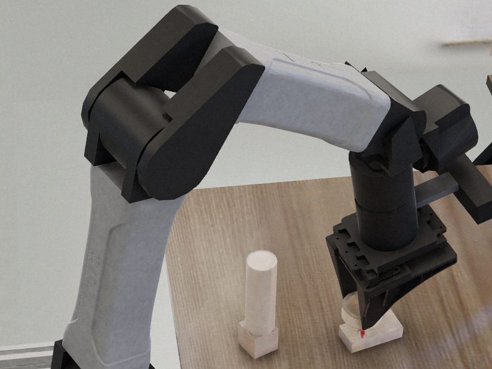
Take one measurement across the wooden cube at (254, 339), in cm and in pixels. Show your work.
True size ≈ 4.2 cm
Endpoints: (238, 339), (278, 339)
Apparent size = 278 - 238 = 40 px
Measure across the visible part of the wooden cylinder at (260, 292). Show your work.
True size ≈ 3.0 cm
Endpoints: (245, 292), (275, 293)
Apparent size = sqrt((275 - 245)^2 + (293 - 292)^2) = 30 px
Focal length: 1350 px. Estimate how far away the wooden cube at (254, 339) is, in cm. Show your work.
Distance = focal length * true size / apparent size = 1350 * 4.2 / 40 = 141.8 cm
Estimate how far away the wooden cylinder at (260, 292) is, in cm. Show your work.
Distance = focal length * true size / apparent size = 1350 * 3.0 / 30 = 135.0 cm
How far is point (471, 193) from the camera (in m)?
1.27
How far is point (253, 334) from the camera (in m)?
1.36
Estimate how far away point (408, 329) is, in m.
1.42
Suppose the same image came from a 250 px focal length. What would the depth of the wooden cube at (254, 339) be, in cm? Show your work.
Distance = focal length * true size / apparent size = 250 * 4.2 / 40 = 26.2 cm
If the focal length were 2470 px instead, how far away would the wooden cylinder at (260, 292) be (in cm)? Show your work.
Distance = focal length * true size / apparent size = 2470 * 3.0 / 30 = 247.0 cm
